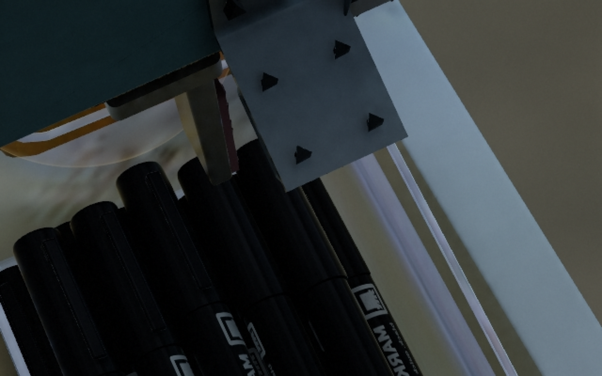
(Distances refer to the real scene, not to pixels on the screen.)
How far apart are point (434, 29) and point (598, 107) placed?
13.1 cm

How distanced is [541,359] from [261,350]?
76 millimetres

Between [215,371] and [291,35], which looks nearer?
[291,35]

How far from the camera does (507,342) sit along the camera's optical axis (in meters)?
0.538

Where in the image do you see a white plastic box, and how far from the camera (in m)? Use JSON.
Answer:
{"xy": [359, 198], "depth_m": 0.550}

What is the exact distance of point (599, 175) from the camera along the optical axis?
1.449m

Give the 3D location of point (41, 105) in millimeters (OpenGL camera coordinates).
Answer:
(-51, 16, -418)

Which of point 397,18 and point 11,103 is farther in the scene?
point 397,18

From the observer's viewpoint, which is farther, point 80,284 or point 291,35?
point 80,284

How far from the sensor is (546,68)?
1.488 m

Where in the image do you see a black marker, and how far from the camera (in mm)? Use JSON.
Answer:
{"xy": [296, 351], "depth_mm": 549}

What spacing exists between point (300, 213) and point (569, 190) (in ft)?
2.946

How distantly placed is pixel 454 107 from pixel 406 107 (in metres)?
0.013

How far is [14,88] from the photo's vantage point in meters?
0.408

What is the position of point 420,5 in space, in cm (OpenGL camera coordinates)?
(8.6, 13.2, -151.4)

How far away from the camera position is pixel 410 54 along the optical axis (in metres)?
0.563

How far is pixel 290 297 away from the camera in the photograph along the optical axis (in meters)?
0.562

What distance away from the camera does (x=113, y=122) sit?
57.8 cm

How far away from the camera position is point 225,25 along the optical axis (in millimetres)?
417
